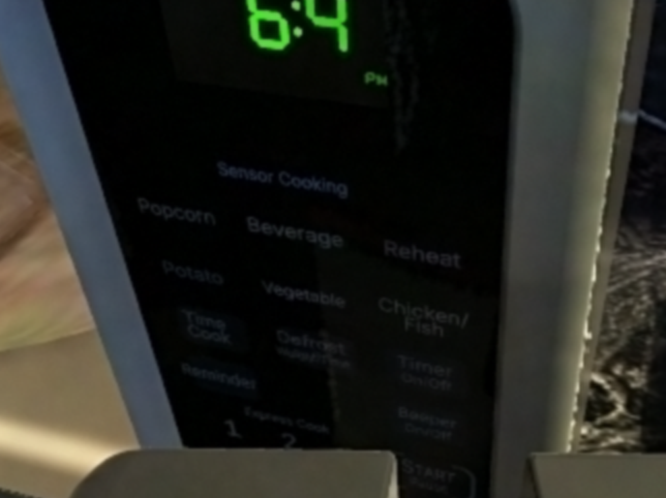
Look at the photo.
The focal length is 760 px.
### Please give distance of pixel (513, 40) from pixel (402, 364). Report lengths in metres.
0.077 metres

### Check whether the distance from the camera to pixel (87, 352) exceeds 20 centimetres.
yes

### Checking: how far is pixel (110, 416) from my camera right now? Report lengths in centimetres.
37.0 centimetres

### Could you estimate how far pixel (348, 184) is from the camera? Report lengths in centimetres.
13.8 centimetres

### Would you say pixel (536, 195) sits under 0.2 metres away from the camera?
yes

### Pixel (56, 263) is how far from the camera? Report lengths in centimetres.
46.4 centimetres

